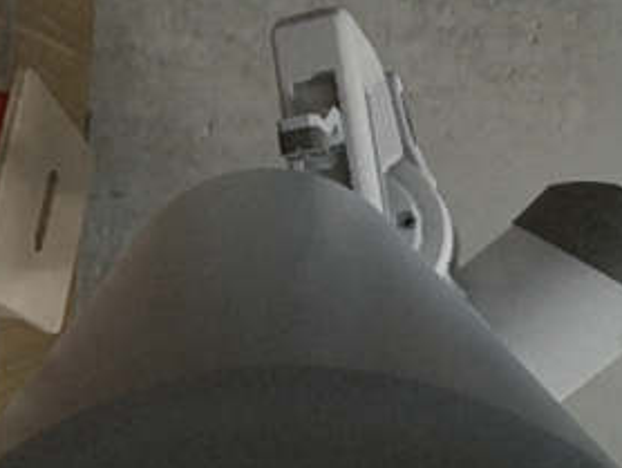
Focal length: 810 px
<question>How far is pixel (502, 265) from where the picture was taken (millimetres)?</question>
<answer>about 479 mm</answer>
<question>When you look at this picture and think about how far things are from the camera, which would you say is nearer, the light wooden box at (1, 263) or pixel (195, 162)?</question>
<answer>the light wooden box at (1, 263)</answer>
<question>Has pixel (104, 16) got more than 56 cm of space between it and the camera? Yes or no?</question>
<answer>yes</answer>
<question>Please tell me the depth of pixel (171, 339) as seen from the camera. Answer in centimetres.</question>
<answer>about 6.5 cm</answer>
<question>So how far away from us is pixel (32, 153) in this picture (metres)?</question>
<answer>about 0.521 m</answer>
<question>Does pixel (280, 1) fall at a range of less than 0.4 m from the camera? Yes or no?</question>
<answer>no</answer>
